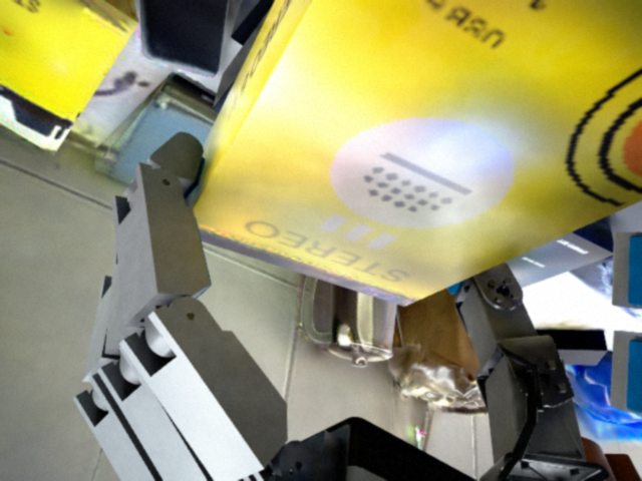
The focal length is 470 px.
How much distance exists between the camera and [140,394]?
175mm

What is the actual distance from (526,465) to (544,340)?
0.053m

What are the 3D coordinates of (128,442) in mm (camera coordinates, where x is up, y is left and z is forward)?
(-81, 77, 189)

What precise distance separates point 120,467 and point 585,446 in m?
0.327

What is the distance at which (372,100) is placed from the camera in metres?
0.134

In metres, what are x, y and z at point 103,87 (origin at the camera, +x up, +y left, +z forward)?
(0.184, 0.261, 0.568)

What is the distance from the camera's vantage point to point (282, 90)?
0.134 meters

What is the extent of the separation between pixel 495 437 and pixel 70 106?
0.502 meters

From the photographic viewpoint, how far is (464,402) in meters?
0.877

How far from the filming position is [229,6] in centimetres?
45.4

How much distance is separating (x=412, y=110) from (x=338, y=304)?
2.032 feet

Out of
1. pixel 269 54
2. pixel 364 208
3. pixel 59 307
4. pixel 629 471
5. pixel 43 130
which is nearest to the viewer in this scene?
pixel 269 54

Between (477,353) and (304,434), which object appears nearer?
(477,353)

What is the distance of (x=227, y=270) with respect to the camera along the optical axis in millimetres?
754

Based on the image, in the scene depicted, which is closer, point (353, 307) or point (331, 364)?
point (353, 307)

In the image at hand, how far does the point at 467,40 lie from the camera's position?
11.4 centimetres

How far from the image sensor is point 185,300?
160 mm

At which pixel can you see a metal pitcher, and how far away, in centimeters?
[361, 341], 69.3 centimeters
